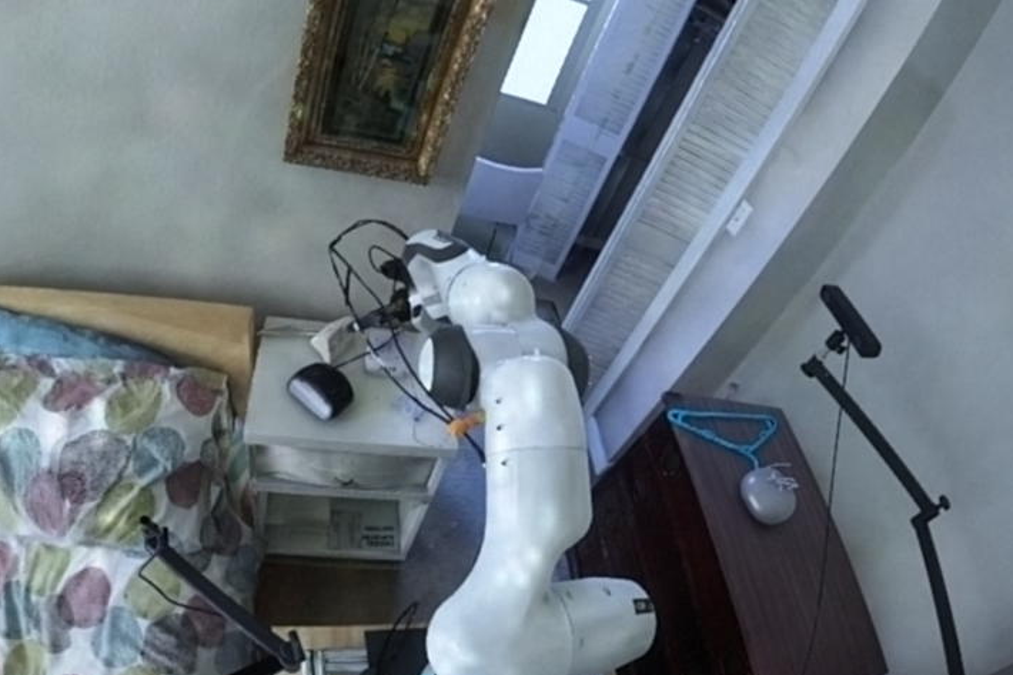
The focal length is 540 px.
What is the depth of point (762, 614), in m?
1.013
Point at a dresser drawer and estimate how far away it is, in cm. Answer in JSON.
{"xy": [657, 554], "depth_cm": 134.3}
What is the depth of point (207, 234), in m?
1.071
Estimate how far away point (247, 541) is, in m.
1.250
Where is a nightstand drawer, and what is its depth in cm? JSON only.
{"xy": [373, 468], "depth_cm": 118.7}
